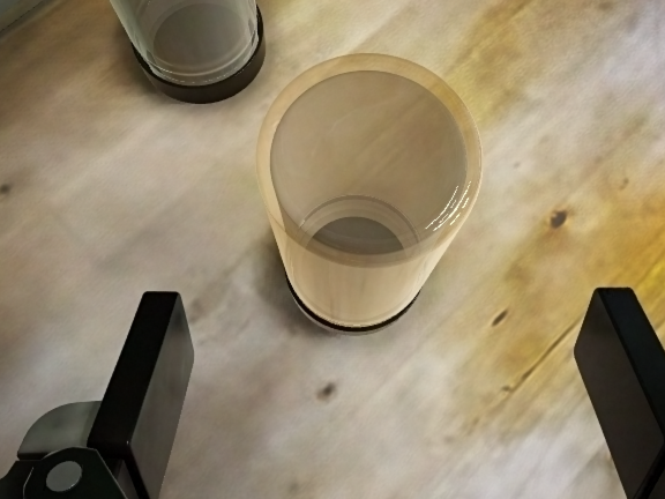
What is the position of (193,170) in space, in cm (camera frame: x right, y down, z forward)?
(-5.3, -3.0, 23.8)

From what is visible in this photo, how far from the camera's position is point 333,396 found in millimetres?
216

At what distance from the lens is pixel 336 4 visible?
25.7cm

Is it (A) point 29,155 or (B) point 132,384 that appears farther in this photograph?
(A) point 29,155

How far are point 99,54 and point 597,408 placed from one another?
22.2cm

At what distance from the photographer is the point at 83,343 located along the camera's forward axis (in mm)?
221

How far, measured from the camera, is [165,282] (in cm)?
22.7

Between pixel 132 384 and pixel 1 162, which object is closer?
pixel 132 384

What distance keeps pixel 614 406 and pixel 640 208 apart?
0.458 feet

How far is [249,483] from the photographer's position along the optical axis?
209 mm

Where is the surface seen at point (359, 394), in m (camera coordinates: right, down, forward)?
(0.009, 0.050, 0.216)

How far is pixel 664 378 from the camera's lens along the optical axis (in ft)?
0.351

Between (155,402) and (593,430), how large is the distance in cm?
16.1

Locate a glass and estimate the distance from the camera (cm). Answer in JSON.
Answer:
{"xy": [379, 215], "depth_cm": 12.4}

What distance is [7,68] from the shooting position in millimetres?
250

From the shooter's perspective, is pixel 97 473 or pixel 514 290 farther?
pixel 514 290

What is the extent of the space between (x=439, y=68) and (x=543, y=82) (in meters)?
0.042

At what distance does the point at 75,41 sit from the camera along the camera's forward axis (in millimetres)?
253
